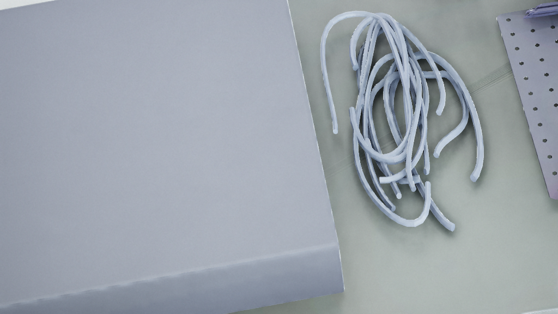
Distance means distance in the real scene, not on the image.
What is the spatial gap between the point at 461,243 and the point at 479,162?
0.109 metres

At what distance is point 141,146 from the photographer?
194.2cm

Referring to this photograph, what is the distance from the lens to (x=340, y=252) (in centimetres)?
192.5

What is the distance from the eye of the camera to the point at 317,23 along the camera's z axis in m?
2.165

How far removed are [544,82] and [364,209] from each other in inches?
10.97

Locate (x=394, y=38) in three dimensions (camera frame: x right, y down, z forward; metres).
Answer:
(0.143, -0.147, 2.099)

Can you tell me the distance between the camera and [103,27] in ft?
6.803

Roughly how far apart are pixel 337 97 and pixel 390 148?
0.108 metres

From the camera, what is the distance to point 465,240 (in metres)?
1.917

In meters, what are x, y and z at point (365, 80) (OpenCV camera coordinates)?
(0.107, -0.093, 2.071)

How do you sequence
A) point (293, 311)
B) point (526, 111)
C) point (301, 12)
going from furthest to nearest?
1. point (301, 12)
2. point (526, 111)
3. point (293, 311)

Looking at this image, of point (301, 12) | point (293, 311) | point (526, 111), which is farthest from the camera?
point (301, 12)

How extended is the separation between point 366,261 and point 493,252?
0.472 ft

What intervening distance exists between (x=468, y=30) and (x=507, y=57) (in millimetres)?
68

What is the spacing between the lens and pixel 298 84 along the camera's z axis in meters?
1.978

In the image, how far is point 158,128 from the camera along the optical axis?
1.957 metres

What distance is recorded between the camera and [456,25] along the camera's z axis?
2136 mm

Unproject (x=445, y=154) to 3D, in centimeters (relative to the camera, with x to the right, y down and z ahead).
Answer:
(19.7, -0.4, 200.2)

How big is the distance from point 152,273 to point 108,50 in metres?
0.346

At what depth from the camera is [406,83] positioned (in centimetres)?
204.0

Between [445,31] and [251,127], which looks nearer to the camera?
[251,127]

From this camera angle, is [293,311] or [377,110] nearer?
[293,311]

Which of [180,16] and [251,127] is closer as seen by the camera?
[251,127]
